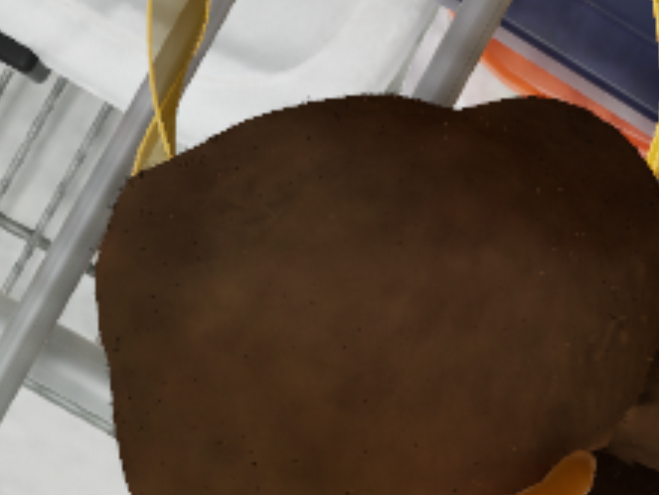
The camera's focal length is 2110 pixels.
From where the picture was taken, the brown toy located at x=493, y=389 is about 12.8 cm away.
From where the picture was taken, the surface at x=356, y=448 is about 12.9 cm away.
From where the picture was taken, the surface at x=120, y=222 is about 13.4 cm away.
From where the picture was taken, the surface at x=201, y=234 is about 12.9 cm away.
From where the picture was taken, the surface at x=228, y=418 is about 13.0 cm away.
